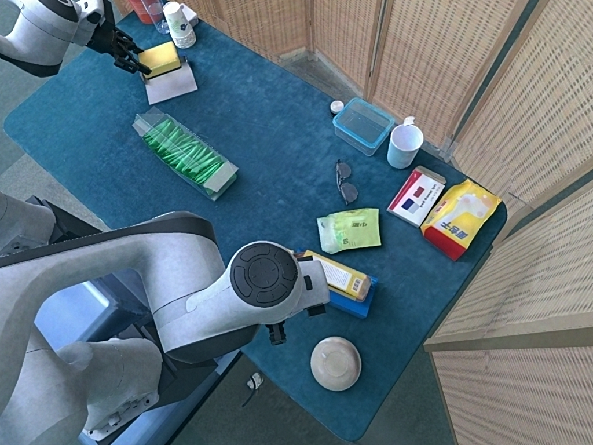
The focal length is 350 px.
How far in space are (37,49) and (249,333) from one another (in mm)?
792

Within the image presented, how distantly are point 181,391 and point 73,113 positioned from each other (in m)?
0.918

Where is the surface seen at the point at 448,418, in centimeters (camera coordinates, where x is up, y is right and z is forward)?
(-73.8, 57.4, 132.9)

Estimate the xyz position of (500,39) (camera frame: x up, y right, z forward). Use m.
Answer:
(0.581, 0.649, 1.120)

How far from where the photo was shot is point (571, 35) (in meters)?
0.935

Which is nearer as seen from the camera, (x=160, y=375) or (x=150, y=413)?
(x=160, y=375)

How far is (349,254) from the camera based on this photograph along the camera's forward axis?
886 mm

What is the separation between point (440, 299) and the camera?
0.831 m

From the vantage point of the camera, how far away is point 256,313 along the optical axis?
35.9 cm

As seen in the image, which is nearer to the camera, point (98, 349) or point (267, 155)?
point (98, 349)

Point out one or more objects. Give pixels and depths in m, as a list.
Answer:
- clear box (187,154): 0.840 m
- yellow sponge (163,63): 1.005 m
- white bowl (330,356): 0.751 m

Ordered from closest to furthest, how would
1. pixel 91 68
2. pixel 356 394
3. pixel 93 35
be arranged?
pixel 356 394, pixel 93 35, pixel 91 68

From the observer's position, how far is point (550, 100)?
104.1cm

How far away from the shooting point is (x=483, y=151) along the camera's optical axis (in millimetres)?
1438

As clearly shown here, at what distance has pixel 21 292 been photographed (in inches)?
11.29

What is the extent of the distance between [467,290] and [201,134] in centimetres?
121.2

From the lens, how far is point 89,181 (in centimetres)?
102.4

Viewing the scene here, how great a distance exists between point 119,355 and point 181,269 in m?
0.423
